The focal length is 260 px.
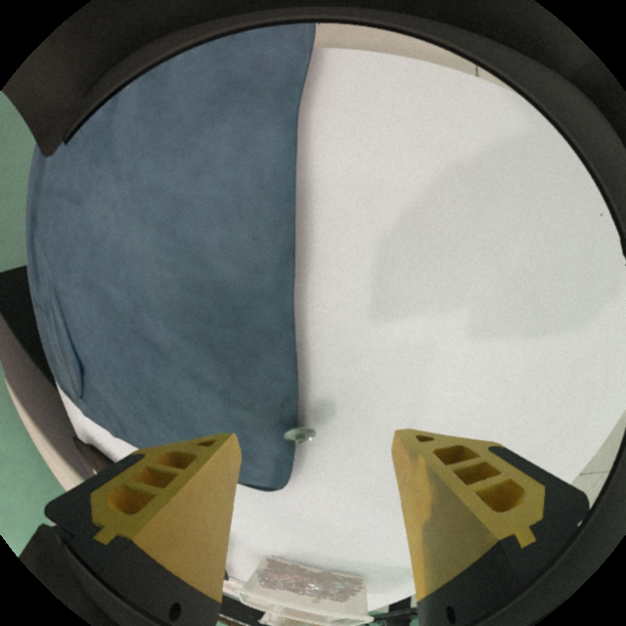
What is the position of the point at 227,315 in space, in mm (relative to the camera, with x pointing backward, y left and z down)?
(-127, 43, 1)

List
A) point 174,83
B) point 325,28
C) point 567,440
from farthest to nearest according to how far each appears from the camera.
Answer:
point 325,28
point 567,440
point 174,83

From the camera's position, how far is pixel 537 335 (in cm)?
10.7

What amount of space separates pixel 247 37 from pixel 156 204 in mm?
106

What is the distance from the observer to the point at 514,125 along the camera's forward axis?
0.262 feet

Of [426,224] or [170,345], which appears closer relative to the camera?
[426,224]

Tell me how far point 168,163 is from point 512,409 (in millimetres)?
242

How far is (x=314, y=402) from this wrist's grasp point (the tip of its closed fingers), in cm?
6.3

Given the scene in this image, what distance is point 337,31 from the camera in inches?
11.67

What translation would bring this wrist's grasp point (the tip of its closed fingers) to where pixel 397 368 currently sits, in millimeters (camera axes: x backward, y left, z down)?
(-44, -44, -19)

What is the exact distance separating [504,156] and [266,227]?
0.121m

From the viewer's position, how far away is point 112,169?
11.7cm

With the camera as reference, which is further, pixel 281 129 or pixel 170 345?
pixel 170 345

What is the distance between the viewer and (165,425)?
0.171 m

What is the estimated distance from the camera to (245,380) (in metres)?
0.141

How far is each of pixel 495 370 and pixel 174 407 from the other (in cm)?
20.4

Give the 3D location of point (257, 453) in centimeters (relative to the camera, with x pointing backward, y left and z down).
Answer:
(-15.6, 3.7, 9.3)

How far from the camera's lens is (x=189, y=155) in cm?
10.6

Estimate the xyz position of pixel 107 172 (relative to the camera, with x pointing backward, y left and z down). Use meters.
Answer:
(-0.118, 0.135, -0.092)

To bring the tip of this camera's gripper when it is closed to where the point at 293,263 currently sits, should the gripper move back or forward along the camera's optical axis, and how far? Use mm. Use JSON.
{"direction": "forward", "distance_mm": 31}

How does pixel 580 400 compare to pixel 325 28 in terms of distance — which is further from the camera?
pixel 325 28

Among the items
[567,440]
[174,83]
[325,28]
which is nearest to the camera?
[174,83]

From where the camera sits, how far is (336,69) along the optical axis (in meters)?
0.092

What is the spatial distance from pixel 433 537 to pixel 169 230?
16.3cm

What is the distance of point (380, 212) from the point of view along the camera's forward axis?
11.2 cm

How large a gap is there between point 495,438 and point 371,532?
0.152 metres

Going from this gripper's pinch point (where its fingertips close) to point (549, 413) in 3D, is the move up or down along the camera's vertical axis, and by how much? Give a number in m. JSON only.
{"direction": "down", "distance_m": 0.019}
